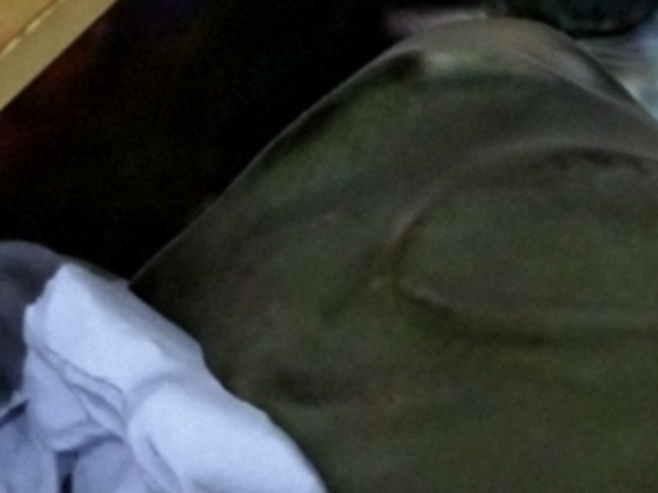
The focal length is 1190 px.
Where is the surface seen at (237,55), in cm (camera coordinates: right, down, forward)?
(-3.6, -7.6, 47.1)

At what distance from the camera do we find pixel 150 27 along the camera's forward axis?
1.686ft

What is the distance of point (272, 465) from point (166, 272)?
9.1cm

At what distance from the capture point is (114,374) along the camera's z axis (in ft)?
1.165

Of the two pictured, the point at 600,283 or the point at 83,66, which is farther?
the point at 83,66

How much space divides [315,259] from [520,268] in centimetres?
7.7

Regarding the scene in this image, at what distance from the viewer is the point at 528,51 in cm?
47.3

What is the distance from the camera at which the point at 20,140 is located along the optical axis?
460 millimetres

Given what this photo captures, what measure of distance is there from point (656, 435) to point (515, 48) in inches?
7.82

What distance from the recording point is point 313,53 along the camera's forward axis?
473mm

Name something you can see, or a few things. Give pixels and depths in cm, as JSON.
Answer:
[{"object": "dark green cloth", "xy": [604, 381], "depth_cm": 32.4}]

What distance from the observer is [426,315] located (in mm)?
355

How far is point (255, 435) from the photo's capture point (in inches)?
13.54

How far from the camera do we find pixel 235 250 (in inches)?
15.83

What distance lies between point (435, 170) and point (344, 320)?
64 millimetres

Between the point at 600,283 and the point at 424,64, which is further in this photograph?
the point at 424,64

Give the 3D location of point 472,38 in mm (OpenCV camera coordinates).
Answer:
(58, -84, 477)
